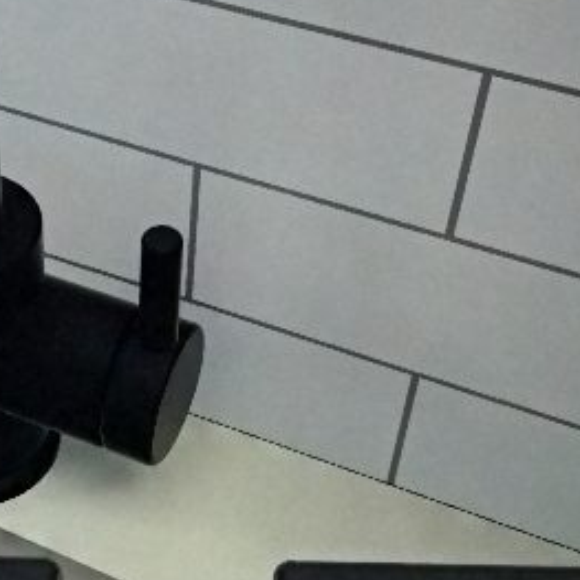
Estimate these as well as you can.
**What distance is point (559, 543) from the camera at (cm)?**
I'd estimate 27.6cm.

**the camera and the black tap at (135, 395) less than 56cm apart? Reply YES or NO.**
YES

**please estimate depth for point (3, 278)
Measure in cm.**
Roughly 22.6cm from the viewpoint.

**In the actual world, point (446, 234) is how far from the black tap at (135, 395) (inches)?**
Approximately 2.5in.

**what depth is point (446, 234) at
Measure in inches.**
It's roughly 9.1in from the lens.

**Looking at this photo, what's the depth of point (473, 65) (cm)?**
Estimated at 20.5cm.

